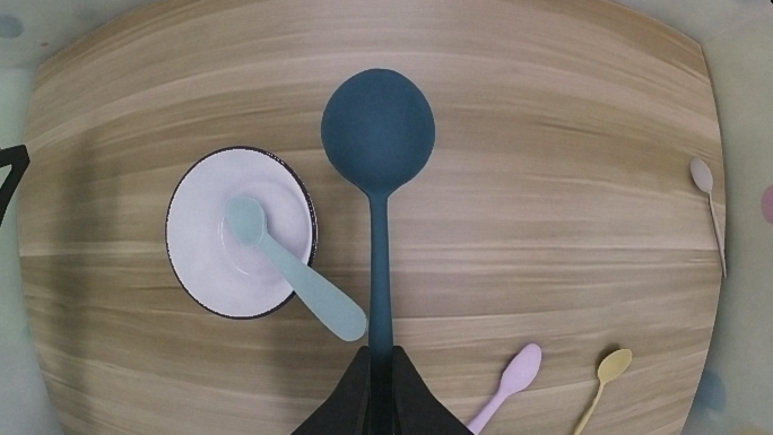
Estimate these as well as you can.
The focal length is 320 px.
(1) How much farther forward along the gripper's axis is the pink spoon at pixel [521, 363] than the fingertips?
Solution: 102 mm
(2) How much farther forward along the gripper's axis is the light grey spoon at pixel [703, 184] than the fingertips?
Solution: 162 mm
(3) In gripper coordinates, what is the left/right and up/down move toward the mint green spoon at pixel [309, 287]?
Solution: left: 41 mm / down: 18 mm
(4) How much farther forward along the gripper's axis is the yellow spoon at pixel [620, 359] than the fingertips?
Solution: 99 mm
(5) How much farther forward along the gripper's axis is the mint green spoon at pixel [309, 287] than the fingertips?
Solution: 73 mm
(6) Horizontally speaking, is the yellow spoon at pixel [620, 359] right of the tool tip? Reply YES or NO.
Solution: YES
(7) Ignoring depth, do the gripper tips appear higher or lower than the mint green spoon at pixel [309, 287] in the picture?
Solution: lower
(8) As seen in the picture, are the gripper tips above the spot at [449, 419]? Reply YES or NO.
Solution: YES
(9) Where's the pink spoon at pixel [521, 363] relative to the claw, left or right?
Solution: right
